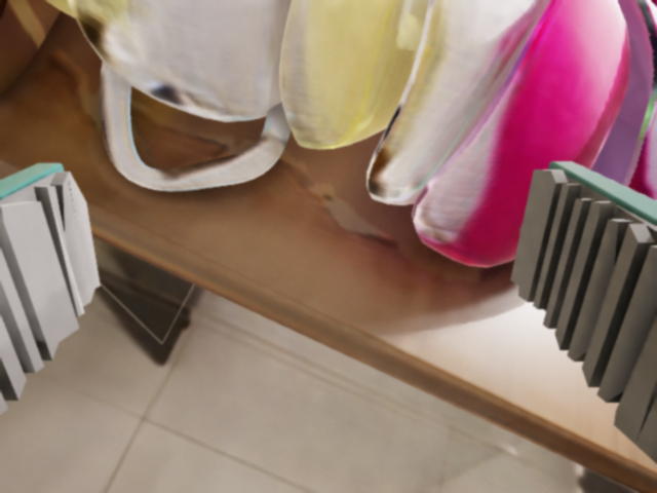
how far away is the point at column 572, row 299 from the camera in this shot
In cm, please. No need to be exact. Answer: around 7 centimetres
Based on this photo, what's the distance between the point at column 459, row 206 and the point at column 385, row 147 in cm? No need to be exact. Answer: around 4 centimetres
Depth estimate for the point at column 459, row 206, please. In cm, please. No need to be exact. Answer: around 17 centimetres
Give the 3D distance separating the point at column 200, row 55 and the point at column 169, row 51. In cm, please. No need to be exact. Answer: around 1 centimetre
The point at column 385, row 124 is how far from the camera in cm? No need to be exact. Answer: around 18 centimetres
